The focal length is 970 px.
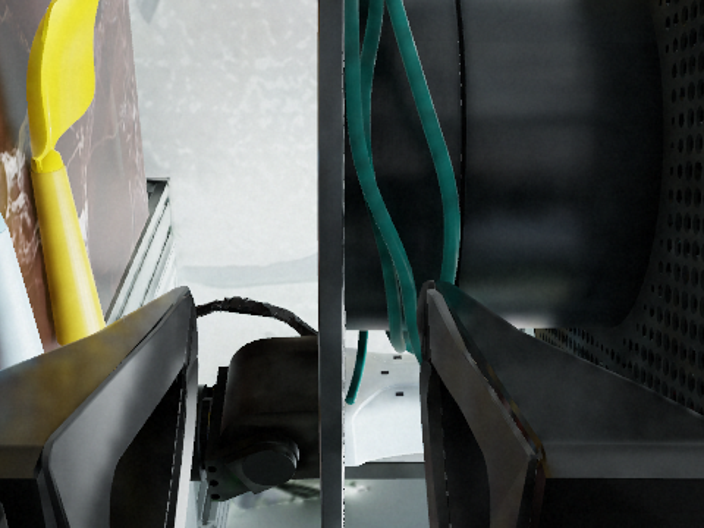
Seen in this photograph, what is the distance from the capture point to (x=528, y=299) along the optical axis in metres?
0.203

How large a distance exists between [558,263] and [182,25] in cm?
69.0

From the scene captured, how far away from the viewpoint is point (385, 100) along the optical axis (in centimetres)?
18.5

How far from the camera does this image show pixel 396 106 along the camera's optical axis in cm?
18.5

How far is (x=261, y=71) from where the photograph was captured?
84.7 centimetres

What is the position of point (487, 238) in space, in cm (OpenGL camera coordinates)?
(2.7, 0.5, -19.2)

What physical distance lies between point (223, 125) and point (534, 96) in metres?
0.705

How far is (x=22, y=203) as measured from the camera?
492mm

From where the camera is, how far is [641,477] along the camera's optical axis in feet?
0.251

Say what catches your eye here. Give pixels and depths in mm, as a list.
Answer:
- yellow shovel (50,91): 493 mm

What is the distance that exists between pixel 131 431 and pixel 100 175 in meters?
0.568

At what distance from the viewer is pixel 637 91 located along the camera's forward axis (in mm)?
187

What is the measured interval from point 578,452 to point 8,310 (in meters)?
0.384

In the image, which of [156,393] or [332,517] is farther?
[332,517]

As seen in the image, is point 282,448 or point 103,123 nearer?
point 282,448

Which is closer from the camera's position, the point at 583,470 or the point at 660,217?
the point at 583,470

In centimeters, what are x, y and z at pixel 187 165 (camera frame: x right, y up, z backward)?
(-15.1, 9.0, -88.6)

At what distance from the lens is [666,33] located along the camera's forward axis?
18.4cm
